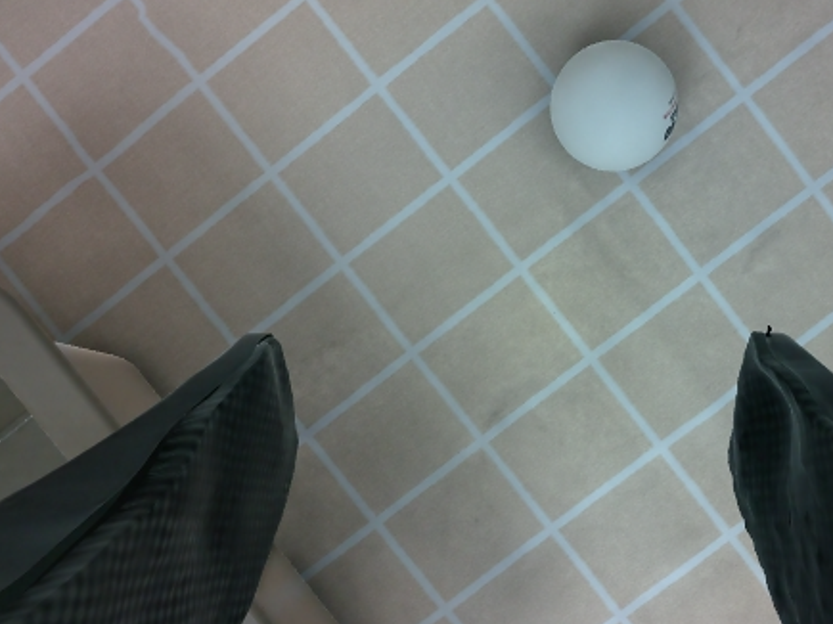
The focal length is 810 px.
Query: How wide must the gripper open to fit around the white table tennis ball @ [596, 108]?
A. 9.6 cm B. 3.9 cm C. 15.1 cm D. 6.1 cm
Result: B.
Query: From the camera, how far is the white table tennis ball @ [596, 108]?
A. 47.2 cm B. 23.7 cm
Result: B.
